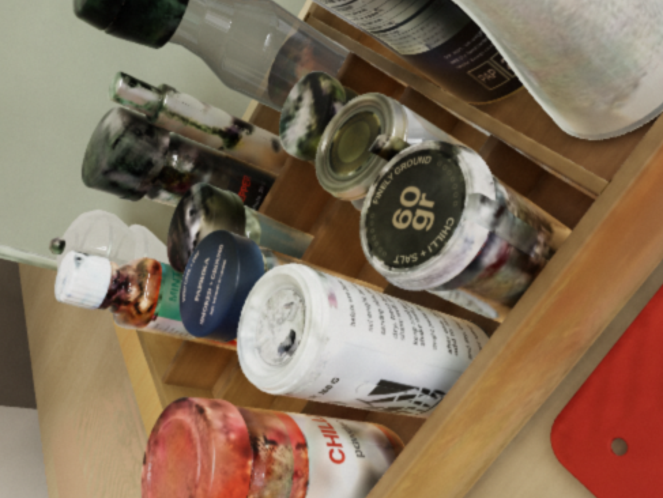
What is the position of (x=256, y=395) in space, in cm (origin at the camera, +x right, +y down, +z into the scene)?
(-4.7, 9.2, 37.3)

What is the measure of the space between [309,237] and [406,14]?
0.494 feet

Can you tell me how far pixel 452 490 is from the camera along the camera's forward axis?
26.7 cm

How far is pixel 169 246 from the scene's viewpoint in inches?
13.34

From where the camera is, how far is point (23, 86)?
0.443 metres

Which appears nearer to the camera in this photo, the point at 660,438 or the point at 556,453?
the point at 660,438

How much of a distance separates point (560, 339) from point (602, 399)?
0.100 ft

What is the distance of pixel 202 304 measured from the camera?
10.63 inches

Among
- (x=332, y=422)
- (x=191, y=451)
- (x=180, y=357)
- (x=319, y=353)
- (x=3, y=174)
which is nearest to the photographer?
(x=319, y=353)

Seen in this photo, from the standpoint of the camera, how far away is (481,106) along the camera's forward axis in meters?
0.322

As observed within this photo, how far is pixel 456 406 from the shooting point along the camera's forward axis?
232mm

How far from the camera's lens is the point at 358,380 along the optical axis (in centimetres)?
22.0

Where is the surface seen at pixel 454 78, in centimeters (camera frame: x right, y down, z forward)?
(6.0, -8.3, 29.9)

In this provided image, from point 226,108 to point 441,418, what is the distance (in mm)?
371

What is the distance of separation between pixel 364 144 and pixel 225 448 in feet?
0.447

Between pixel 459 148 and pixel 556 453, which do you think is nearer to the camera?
pixel 459 148

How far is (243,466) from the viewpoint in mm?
224
